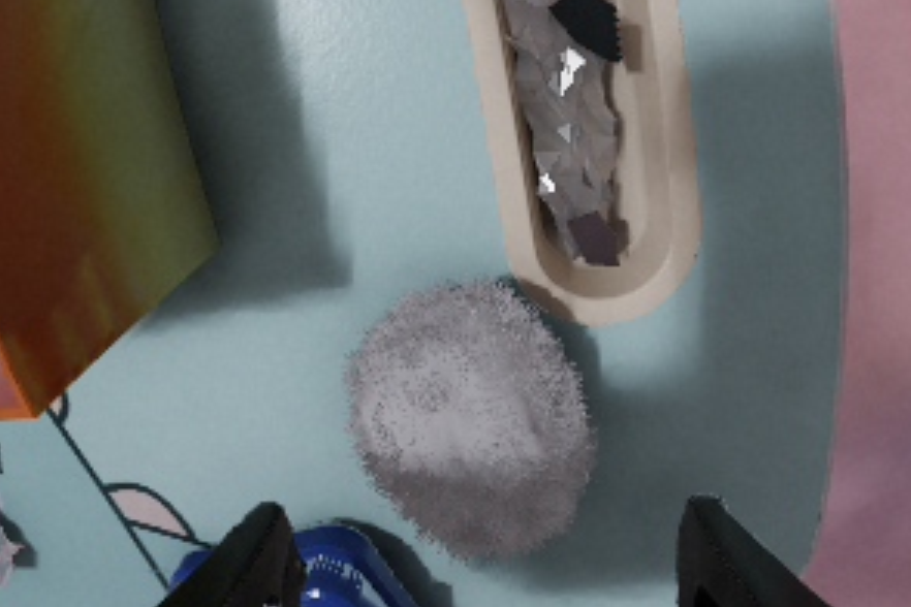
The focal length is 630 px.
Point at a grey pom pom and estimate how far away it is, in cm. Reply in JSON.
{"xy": [509, 478], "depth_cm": 9.9}
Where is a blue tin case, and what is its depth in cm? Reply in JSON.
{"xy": [317, 546], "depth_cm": 13.6}
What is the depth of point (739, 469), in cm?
14.6
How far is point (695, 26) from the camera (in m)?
0.116
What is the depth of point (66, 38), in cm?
8.1
